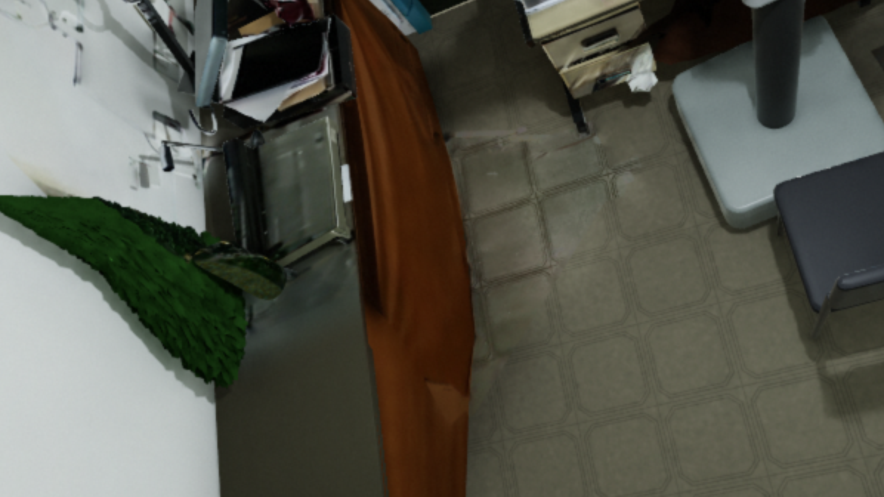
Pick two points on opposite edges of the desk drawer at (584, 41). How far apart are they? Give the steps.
Physical span ≈ 32.9 cm
Edges: (548, 56), (642, 18)
Span in the image = √((642 − 548)² + (56 − 18)²) = 101 px
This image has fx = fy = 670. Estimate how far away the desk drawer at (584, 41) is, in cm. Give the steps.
Distance from the camera = focal length × physical span ÷ span in the image = 670 × 32.9 ÷ 101 = 218.2 cm
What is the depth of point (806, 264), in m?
1.96
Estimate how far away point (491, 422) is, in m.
2.66
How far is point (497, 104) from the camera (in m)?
2.99
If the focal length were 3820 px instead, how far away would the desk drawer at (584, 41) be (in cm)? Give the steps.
Distance from the camera = focal length × physical span ÷ span in the image = 3820 × 32.9 ÷ 101 = 1244.3 cm
